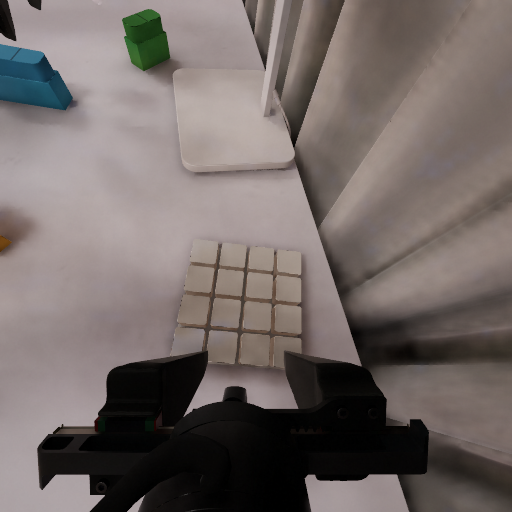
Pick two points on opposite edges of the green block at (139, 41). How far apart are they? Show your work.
True size ≈ 6.7 cm
Edge pixels: (126, 45), (165, 34)
Apparent size = sqrt((165 - 126)^2 + (45 - 34)^2) = 41 px
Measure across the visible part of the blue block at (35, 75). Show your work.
True size ≈ 7.4 cm
Edge pixels: (31, 104), (39, 51)
Apparent size = sqrt((39 - 31)^2 + (104 - 51)^2) = 54 px
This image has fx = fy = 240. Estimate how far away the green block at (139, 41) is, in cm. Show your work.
Distance from the camera = focal length * true size / apparent size = 240 * 6.7 / 41 = 39.2 cm
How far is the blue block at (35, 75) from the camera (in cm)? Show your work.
Distance from the camera = focal length * true size / apparent size = 240 * 7.4 / 54 = 32.9 cm
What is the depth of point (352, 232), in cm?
34.3
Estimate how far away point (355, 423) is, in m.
0.11
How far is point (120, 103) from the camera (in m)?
0.37
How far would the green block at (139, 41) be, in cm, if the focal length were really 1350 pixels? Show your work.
Distance from the camera = focal length * true size / apparent size = 1350 * 6.7 / 41 = 220.6 cm
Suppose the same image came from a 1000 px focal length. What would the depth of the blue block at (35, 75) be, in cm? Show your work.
Distance from the camera = focal length * true size / apparent size = 1000 * 7.4 / 54 = 137.0 cm
